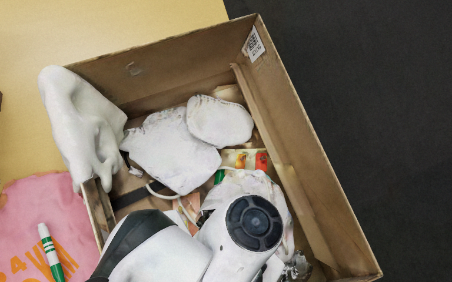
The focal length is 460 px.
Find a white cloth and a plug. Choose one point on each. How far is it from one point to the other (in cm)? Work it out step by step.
White cloth: at (62, 91), depth ≈ 69.6 cm
Plug: at (137, 173), depth ≈ 91.4 cm
Difference across the image ≈ 15.6 cm
Depth difference = 91.4 − 69.6 = 21.8 cm
Straight-line distance = √(difference across the image² + depth difference²) = √(15.6² + 21.8²) = 26.8 cm
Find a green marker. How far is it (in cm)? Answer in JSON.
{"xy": [55, 264], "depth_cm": 83.1}
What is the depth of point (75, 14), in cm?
104.5
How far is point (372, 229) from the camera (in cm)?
171.0
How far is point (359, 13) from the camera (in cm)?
203.9
